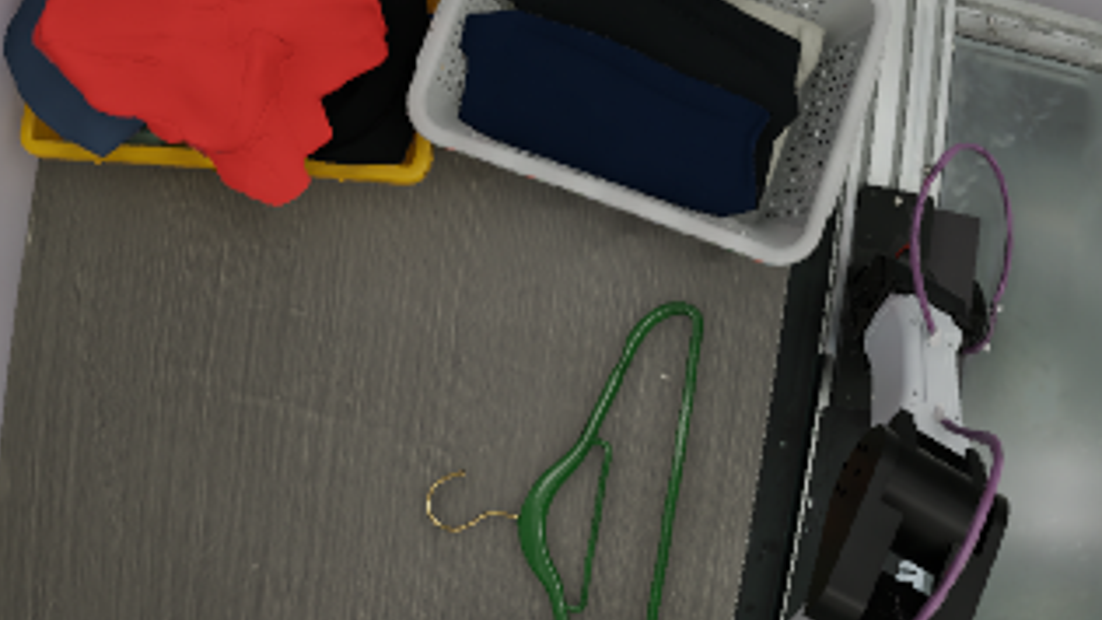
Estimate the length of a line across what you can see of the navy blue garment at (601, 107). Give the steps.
Actual size ~ 25.6 cm
Opposite edges: (465, 58), (755, 163)
Size in pixels = sqrt((755 - 465)**2 + (163 - 58)**2) = 308 px
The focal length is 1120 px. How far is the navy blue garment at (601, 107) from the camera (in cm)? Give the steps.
Distance from the camera = focal length * actual size / size in pixels = 1120 * 25.6 / 308 = 93.1 cm
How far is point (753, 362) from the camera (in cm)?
97.1
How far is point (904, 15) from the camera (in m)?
0.945
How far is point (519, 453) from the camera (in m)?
0.984
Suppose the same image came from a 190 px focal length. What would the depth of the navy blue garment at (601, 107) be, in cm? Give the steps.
Distance from the camera = focal length * actual size / size in pixels = 190 * 25.6 / 308 = 15.8 cm
